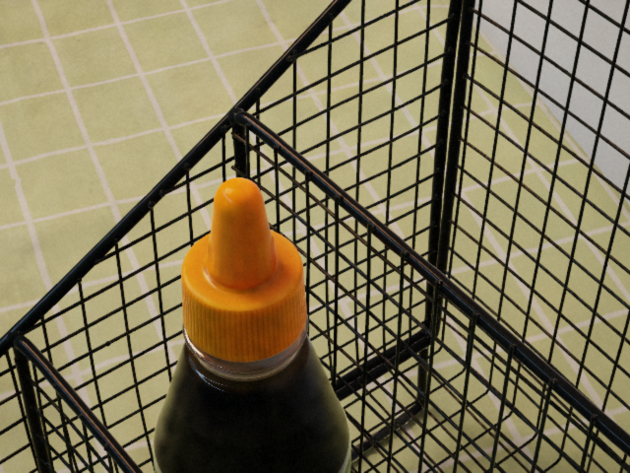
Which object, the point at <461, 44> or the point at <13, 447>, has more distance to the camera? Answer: point at <13, 447>
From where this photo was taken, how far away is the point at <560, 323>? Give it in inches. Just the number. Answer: 23
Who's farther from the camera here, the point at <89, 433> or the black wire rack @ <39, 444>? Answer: point at <89, 433>
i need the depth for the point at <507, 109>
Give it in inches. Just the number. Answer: 27
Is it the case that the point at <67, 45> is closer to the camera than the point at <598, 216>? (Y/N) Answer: N.
